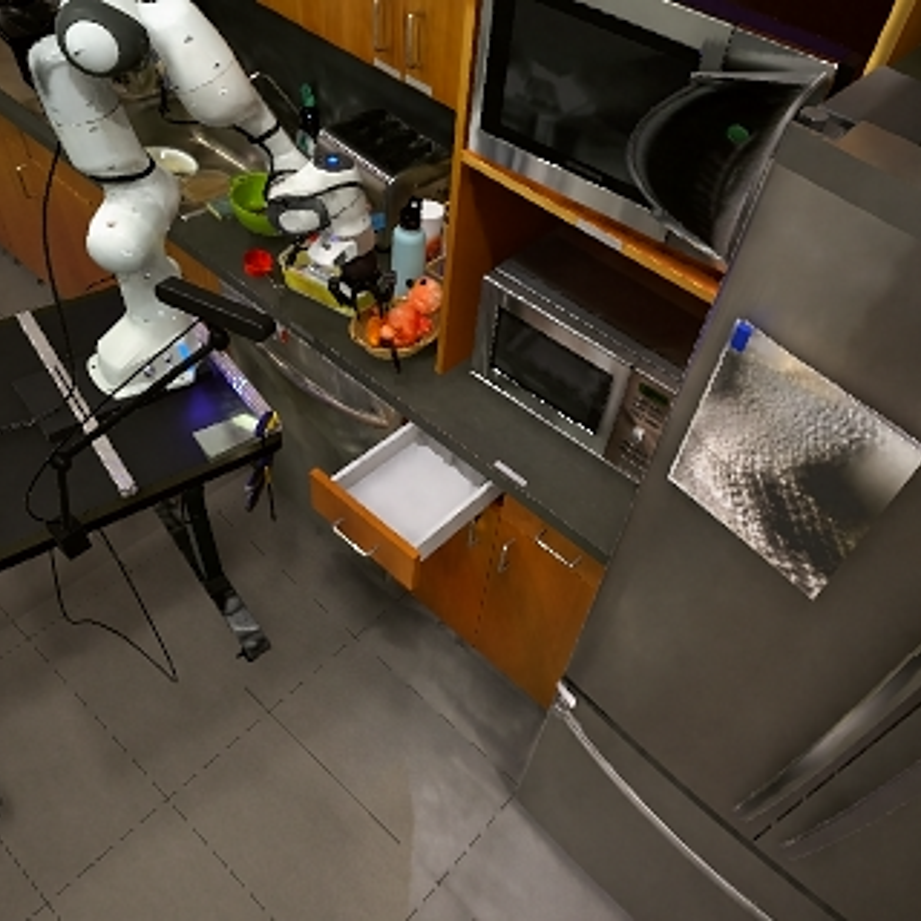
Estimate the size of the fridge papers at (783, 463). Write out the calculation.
Real size ≈ 22.0 cm
Opposite edges: (699, 405), (871, 524)
Size in pixels = √((871 - 699)² + (524 - 405)²) = 209 px
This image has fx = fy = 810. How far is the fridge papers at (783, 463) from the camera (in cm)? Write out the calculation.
Distance from the camera = focal length · real size / size in pixels = 810 · 22.0 / 209 = 85.3 cm
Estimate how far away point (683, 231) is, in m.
1.195
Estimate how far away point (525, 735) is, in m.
2.152
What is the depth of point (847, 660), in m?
0.968
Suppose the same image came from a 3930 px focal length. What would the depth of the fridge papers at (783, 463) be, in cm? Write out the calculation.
Distance from the camera = focal length · real size / size in pixels = 3930 · 22.0 / 209 = 413.7 cm
